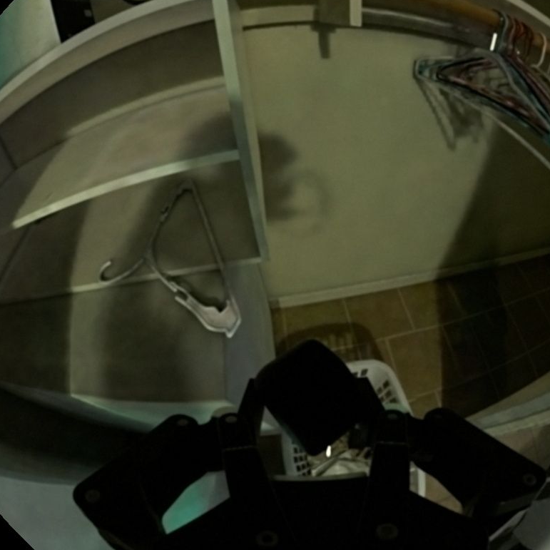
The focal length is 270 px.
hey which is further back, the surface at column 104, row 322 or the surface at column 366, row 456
Of the surface at column 104, row 322 and the surface at column 366, row 456, the camera is farther from the surface at column 366, row 456.
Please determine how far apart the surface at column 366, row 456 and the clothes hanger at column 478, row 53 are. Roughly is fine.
Straight-line distance, the surface at column 366, row 456 to the clothes hanger at column 478, row 53: 49 in.
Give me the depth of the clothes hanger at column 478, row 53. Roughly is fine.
Seen from the camera, the clothes hanger at column 478, row 53 lies at a depth of 11 in.
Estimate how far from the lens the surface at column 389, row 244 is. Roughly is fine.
From the look of it, the surface at column 389, row 244 is 40 in from the camera.
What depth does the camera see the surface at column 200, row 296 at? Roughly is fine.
The distance from the camera to the surface at column 200, row 296 comes out to 16 in.
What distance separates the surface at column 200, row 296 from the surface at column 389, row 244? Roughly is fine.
Straight-line distance, the surface at column 200, row 296 to the surface at column 389, row 244: 34 in.
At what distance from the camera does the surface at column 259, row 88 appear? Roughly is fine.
The surface at column 259, row 88 lies at roughly 21 in from the camera.
